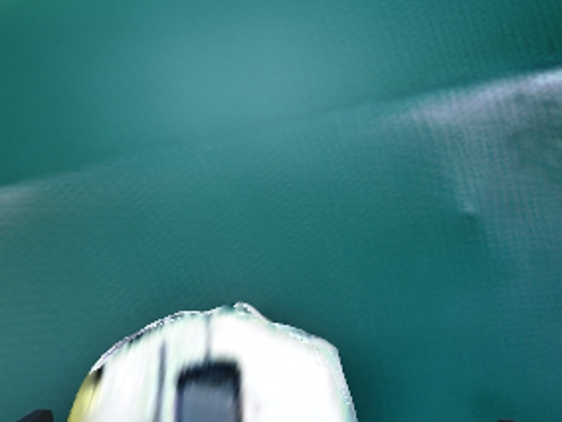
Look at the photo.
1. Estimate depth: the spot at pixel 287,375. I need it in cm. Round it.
11 centimeters.
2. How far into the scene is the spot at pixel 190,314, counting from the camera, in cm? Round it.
11 centimeters.
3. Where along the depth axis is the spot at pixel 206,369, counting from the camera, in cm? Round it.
11 centimeters.
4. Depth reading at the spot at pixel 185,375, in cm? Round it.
11 centimeters.
